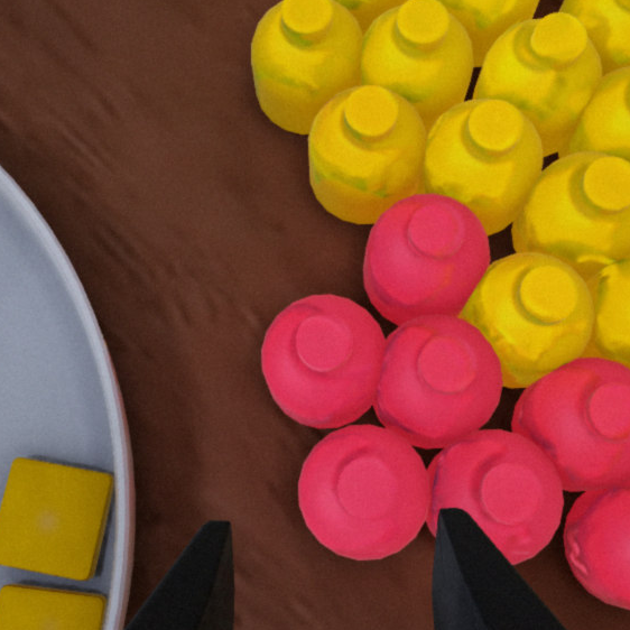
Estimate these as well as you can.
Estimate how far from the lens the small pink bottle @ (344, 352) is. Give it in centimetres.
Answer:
18.1 cm.
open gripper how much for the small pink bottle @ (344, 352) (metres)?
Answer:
0.026 m.
